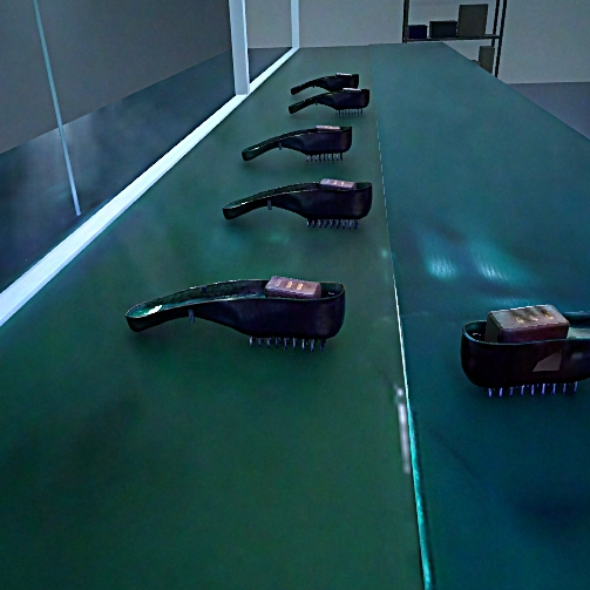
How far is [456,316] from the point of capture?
0.590 meters

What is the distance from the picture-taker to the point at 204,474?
40.2 centimetres

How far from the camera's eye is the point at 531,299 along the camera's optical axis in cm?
61.7

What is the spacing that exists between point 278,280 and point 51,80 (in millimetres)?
508

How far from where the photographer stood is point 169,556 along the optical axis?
1.113 ft

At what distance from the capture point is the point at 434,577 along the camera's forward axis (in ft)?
1.040

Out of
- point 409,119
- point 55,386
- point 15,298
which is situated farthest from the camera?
point 409,119

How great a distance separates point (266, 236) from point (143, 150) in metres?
0.595

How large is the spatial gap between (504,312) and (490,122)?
3.617 feet

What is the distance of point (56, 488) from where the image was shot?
39.3 cm

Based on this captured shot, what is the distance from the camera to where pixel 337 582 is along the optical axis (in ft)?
1.053

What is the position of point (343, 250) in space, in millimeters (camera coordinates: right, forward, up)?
(58, 769, 53)

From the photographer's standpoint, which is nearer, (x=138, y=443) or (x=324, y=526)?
(x=324, y=526)

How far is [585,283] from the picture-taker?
0.649 m

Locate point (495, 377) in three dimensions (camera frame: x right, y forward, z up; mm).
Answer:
(144, 448, -59)

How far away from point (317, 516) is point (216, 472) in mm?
78

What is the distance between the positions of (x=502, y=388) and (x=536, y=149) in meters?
0.842

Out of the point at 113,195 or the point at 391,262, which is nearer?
the point at 391,262

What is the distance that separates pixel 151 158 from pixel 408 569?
1.051m

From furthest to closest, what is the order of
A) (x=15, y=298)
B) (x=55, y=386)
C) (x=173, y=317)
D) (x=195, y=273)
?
1. (x=195, y=273)
2. (x=15, y=298)
3. (x=173, y=317)
4. (x=55, y=386)

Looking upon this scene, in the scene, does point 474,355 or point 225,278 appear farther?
point 225,278

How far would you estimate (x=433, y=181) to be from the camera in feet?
3.345

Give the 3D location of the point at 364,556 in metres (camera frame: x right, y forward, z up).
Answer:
(0.039, 0.337, -0.146)
